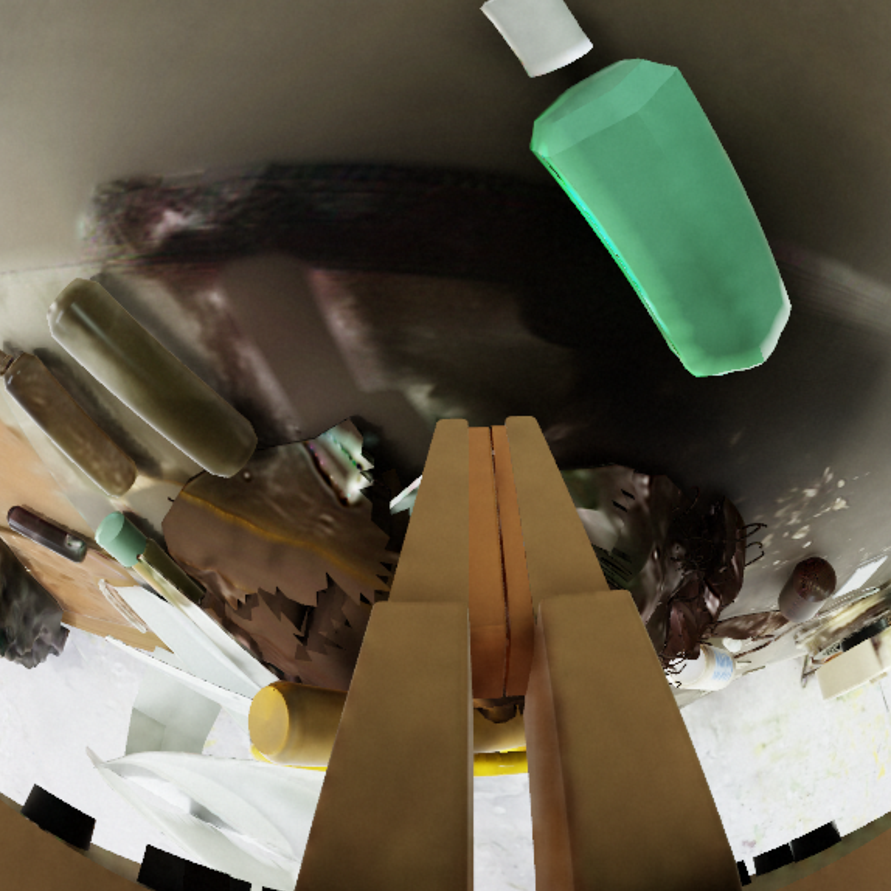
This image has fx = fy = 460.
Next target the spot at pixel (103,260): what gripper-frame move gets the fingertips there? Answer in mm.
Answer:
The move that takes the tool tip to the spot at pixel (103,260), in its own frame, is 79 millimeters left, 33 millimeters up and 22 millimeters forward.
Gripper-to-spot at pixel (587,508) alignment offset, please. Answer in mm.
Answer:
To face the spot at pixel (587,508) head-on, the hand should translate 27 millimeters right and 34 millimeters down.
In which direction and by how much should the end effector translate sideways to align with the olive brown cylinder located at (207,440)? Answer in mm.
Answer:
Taken left-right from the claw, the olive brown cylinder located at (207,440) is located 59 millimeters left.
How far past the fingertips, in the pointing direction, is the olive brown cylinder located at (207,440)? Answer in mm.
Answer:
Along the tool axis, the olive brown cylinder located at (207,440) sits beyond the tool tip by 19 millimeters.
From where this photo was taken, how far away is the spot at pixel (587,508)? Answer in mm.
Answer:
From where the picture was taken, the spot at pixel (587,508) is about 110 millimeters away.
